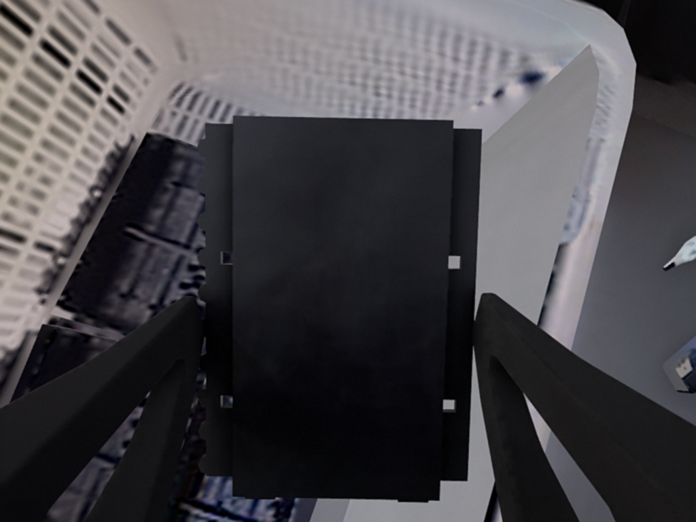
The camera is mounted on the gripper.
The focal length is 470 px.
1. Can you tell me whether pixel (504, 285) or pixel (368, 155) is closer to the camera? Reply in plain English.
That's pixel (368, 155).
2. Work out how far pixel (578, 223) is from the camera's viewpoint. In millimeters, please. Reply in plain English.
The depth is 193 mm.
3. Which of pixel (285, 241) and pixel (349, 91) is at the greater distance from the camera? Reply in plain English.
I think pixel (349, 91).
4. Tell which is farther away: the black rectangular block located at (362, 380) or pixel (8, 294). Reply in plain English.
Pixel (8, 294) is further away.
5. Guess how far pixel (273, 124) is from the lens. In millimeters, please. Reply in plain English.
Maybe 107 mm.
